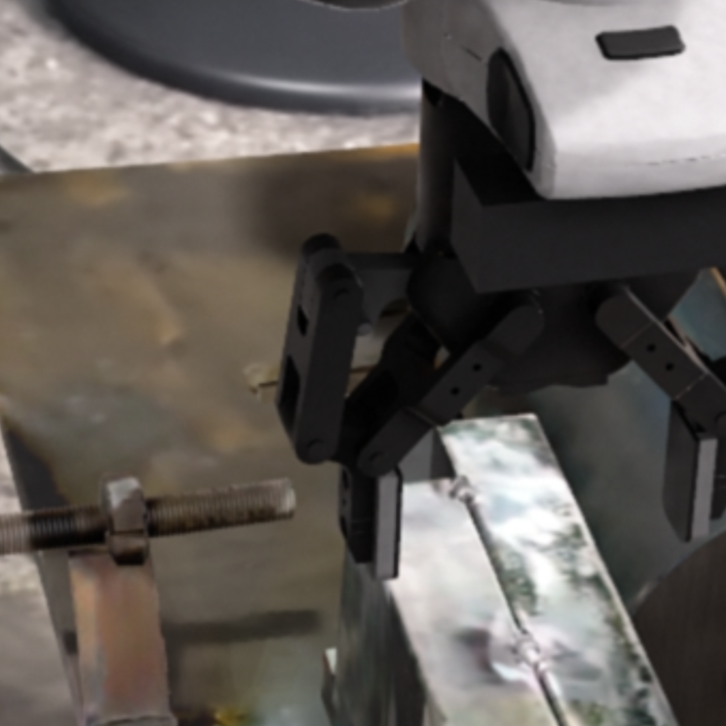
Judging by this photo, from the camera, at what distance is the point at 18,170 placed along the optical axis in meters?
2.545

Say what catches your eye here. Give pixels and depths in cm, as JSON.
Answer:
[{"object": "threaded metal bolt", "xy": [11, 530], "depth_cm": 136.4}]

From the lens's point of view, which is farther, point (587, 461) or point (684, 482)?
point (587, 461)

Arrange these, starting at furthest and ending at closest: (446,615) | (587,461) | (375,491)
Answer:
(587,461) → (446,615) → (375,491)

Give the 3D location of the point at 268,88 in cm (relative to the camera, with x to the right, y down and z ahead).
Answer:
(-6.6, -19.1, 264.4)

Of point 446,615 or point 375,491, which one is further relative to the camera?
point 446,615

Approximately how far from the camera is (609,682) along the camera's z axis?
1.215 meters

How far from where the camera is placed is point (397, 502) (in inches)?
41.60

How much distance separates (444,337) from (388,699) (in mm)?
258

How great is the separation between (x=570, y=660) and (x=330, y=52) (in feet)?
4.812

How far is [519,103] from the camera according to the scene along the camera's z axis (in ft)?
3.065

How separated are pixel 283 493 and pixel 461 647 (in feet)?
0.560

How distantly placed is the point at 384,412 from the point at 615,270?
130 mm

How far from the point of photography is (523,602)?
4.094 feet

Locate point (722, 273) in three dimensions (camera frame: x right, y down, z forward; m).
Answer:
(0.100, -0.025, 1.051)

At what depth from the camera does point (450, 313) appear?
1.027 m

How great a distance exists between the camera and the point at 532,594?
1.252m

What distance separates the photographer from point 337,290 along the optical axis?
1.013 meters
